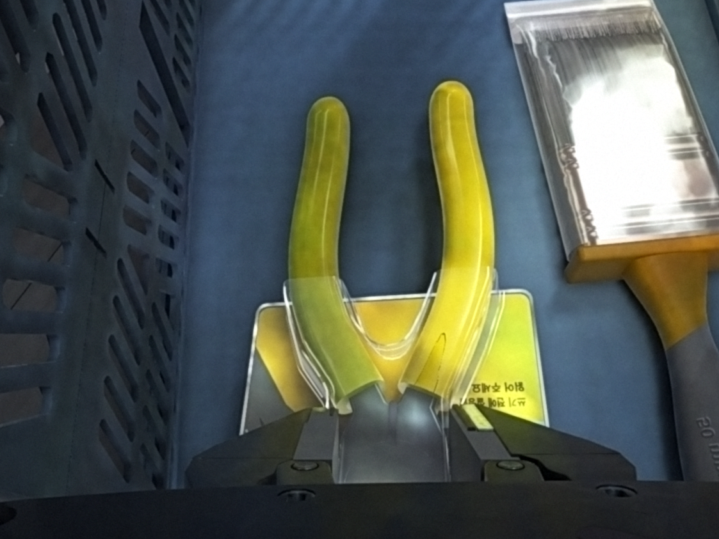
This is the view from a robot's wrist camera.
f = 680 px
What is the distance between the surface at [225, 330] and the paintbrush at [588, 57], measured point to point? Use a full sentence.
The distance separating the surface at [225, 330] and the paintbrush at [588, 57] is roughly 141 millimetres.
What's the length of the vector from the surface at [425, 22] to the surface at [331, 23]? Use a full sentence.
The surface at [331, 23] lies at a distance from the surface at [425, 22] of about 33 millimetres.
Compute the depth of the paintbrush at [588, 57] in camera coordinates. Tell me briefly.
The paintbrush at [588, 57] is at a depth of 215 millimetres.
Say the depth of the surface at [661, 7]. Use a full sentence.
Measured from the camera, the surface at [661, 7] is 241 millimetres away.
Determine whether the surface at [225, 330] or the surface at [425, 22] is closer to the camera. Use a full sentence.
The nearer to the camera, of the surface at [225, 330] and the surface at [425, 22], is the surface at [225, 330].
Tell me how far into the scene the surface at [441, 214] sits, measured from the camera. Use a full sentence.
The range from the camera to the surface at [441, 214] is 208 millimetres.
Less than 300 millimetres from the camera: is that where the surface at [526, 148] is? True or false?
true
